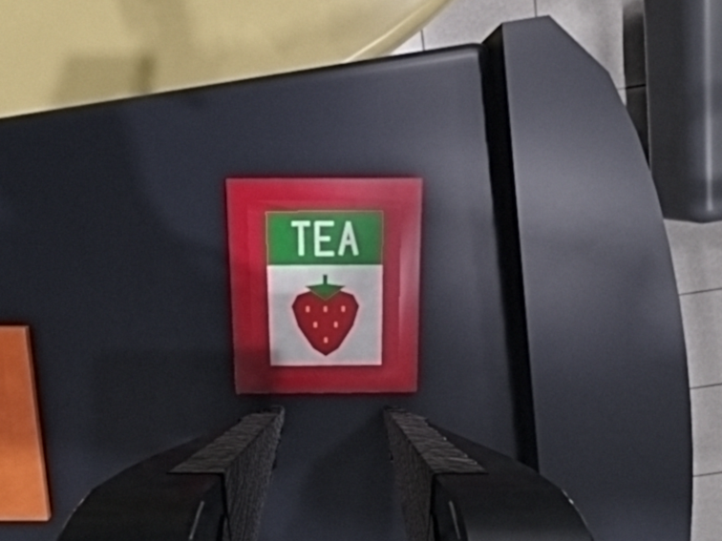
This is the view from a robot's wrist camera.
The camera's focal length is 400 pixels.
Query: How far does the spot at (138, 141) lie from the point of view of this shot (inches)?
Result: 5 inches.
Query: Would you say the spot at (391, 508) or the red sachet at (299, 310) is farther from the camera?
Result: The spot at (391, 508).
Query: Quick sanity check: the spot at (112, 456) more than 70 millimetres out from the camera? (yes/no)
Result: Yes.
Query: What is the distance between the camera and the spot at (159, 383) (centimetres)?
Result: 14 centimetres.
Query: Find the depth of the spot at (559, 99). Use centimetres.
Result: 12 centimetres.
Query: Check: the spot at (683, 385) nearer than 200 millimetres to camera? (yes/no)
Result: Yes.
